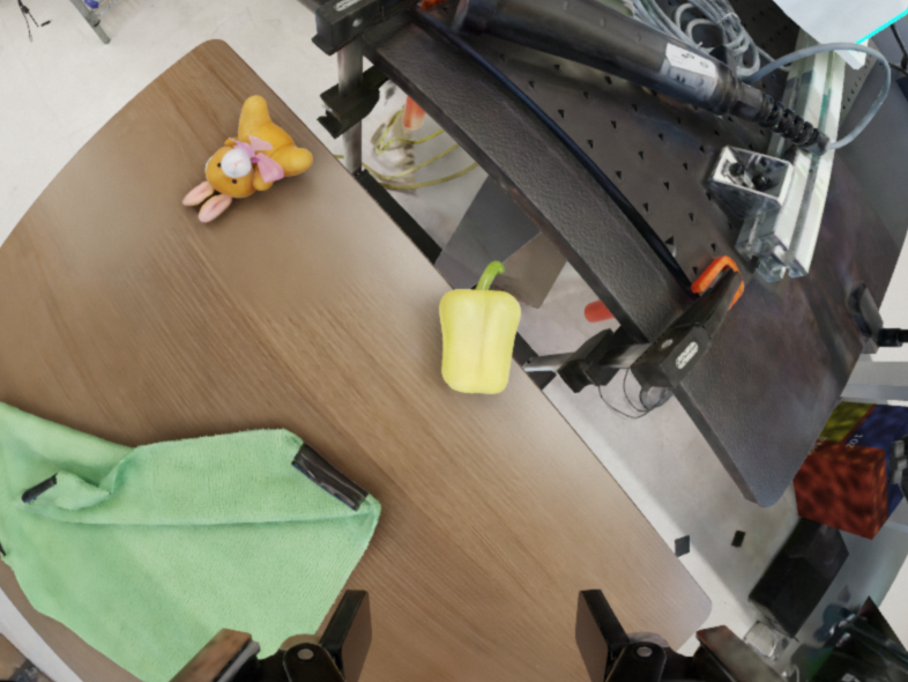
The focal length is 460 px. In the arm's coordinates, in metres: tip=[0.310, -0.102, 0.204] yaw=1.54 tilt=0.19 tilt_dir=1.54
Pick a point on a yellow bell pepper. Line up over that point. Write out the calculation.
Yellow bell pepper: pixel (471, 326)
Going straight down, the gripper lands at: (430, 499)
Gap right in the image ~ 0.018 m
Gap up in the image ~ 0.105 m
Image right, in the arm's axes = (cos(yaw), sin(yaw)) = (cos(1.54), sin(1.54)) = (0.031, 1.000)
Image up, in the arm's axes = (-sin(yaw), cos(yaw)) = (-1.000, 0.031)
Move = gap right * image right + gap up * image up = 0.018 * (0.031, 1.000) + 0.105 * (-1.000, 0.031) = (-0.104, 0.021) m
Goal = tip + move = (0.310, -0.102) + (-0.104, 0.021) = (0.206, -0.081) m
Length of the move = sqrt((-0.104)**2 + 0.021**2) = 0.106 m
Lined up before the move (within 0.02 m)? 0.106 >= 0.02, so no
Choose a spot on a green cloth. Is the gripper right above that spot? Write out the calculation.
Green cloth: pixel (186, 565)
Going straight down, the gripper lands at: (430, 499)
Gap right in the image ~ -0.168 m
Gap up in the image ~ -0.048 m
Image right, in the arm's axes = (cos(yaw), sin(yaw)) = (cos(1.54), sin(1.54)) = (0.031, 1.000)
Image up, in the arm's axes = (-sin(yaw), cos(yaw)) = (-1.000, 0.031)
Move = gap right * image right + gap up * image up = -0.168 * (0.031, 1.000) + (-0.048) * (-1.000, 0.031) = (0.043, -0.169) m
Goal = tip + move = (0.310, -0.102) + (0.043, -0.169) = (0.353, -0.271) m
Length of the move = sqrt(0.043**2 + (-0.169)**2) = 0.174 m
Lined up (within 0.02 m)? 0.174 >= 0.02, so no
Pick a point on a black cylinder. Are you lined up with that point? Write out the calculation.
Black cylinder: pixel (580, 12)
Going straight down, the gripper lands at: (430, 499)
Gap right in the image ~ 0.067 m
Gap up in the image ~ 0.277 m
Image right, in the arm's axes = (cos(yaw), sin(yaw)) = (cos(1.54), sin(1.54)) = (0.031, 1.000)
Image up, in the arm's axes = (-sin(yaw), cos(yaw)) = (-1.000, 0.031)
Move = gap right * image right + gap up * image up = 0.067 * (0.031, 1.000) + 0.277 * (-1.000, 0.031) = (-0.275, 0.076) m
Goal = tip + move = (0.310, -0.102) + (-0.275, 0.076) = (0.035, -0.026) m
Length of the move = sqrt((-0.275)**2 + 0.076**2) = 0.285 m
Lined up (within 0.02 m)? 0.285 >= 0.02, so no
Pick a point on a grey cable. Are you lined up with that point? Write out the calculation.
Grey cable: pixel (808, 50)
Going straight down, the gripper lands at: (430, 499)
Gap right in the image ~ 0.201 m
Gap up in the image ~ 0.272 m
Image right, in the arm's axes = (cos(yaw), sin(yaw)) = (cos(1.54), sin(1.54)) = (0.031, 1.000)
Image up, in the arm's axes = (-sin(yaw), cos(yaw)) = (-1.000, 0.031)
Move = gap right * image right + gap up * image up = 0.201 * (0.031, 1.000) + 0.272 * (-1.000, 0.031) = (-0.266, 0.209) m
Goal = tip + move = (0.310, -0.102) + (-0.266, 0.209) = (0.044, 0.107) m
Length of the move = sqrt((-0.266)**2 + 0.209**2) = 0.338 m
Lined up (within 0.02 m)? 0.338 >= 0.02, so no
